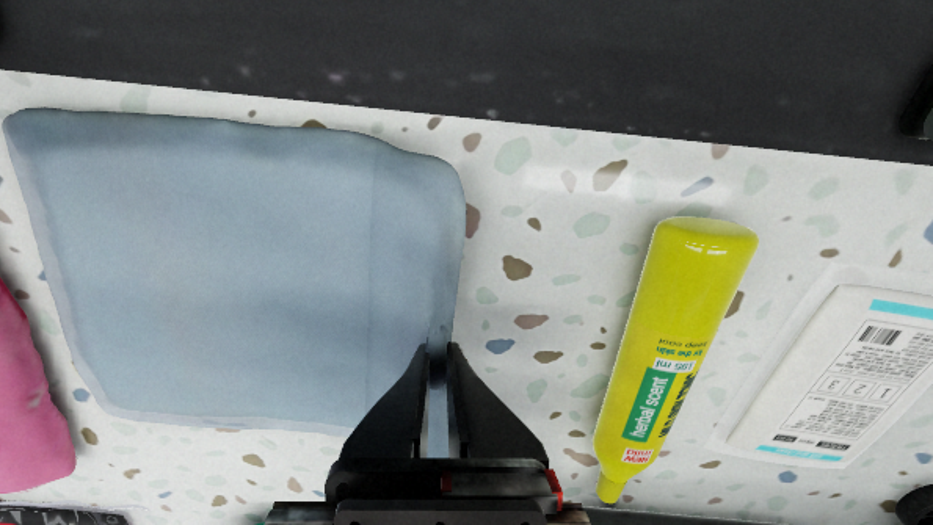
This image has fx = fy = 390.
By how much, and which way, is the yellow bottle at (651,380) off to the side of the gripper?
120 mm right
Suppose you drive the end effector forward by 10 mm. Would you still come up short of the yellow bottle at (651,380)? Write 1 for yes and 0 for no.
1
